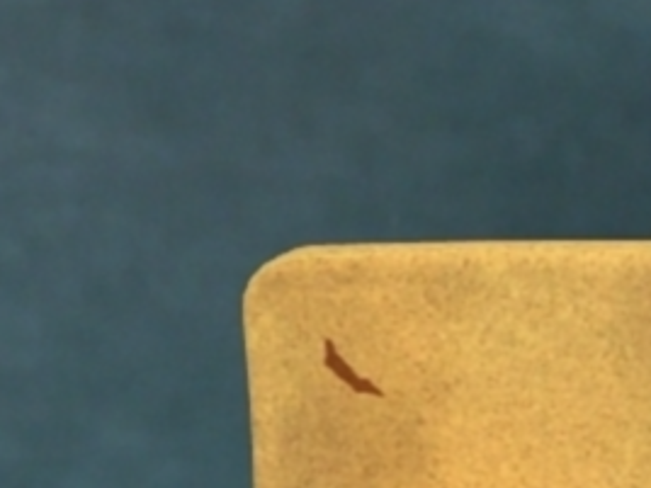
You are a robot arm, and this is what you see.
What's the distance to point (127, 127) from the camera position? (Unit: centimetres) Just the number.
25.1
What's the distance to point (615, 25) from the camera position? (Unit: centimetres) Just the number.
21.9
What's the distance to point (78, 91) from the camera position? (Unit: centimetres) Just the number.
25.3
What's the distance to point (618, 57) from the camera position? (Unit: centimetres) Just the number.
22.0
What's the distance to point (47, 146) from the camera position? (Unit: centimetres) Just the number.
25.7
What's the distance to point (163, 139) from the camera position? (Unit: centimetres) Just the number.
24.9
